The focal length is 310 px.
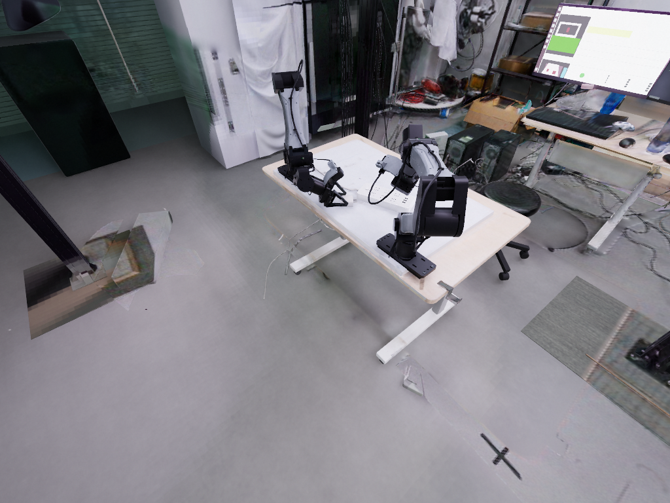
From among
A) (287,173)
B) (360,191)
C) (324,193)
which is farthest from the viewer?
(287,173)

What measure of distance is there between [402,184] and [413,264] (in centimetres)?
25.0

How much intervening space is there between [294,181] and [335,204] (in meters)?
0.17

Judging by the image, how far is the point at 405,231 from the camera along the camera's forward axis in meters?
0.84

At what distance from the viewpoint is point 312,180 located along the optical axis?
1.01 m

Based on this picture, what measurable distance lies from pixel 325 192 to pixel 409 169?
1.070 ft

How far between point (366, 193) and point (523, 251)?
1243mm

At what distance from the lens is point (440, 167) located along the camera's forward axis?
2.089ft

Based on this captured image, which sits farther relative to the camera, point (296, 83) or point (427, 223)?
point (296, 83)

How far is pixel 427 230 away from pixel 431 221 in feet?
0.07

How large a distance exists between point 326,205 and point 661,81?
1.93 metres

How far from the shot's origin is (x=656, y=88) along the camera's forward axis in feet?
5.30

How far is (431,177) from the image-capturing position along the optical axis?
609 millimetres

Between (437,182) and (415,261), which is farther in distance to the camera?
(415,261)

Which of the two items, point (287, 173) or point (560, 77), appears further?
point (560, 77)

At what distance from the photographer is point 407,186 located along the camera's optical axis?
3.105ft

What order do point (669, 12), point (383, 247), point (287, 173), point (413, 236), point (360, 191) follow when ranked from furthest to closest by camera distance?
point (669, 12) → point (287, 173) → point (360, 191) → point (383, 247) → point (413, 236)

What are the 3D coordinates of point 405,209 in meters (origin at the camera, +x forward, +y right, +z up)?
(1.131, 0.259, 0.153)

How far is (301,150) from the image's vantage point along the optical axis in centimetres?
104.6

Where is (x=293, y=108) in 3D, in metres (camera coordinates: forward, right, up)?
(0.988, -0.134, 0.460)

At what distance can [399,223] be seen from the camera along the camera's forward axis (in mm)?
901

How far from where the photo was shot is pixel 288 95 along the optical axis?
97.3 centimetres

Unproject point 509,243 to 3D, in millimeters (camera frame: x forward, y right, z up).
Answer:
(1829, 1039, 49)
